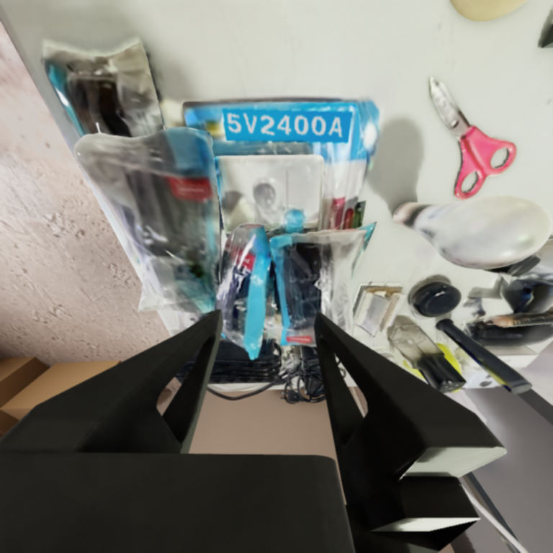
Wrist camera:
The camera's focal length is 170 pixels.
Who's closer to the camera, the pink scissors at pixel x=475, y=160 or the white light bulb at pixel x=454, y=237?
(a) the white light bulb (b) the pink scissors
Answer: (a)
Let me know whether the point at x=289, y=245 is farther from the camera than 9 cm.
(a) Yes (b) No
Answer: (a)
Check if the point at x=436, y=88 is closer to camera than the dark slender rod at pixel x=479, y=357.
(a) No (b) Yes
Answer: (b)
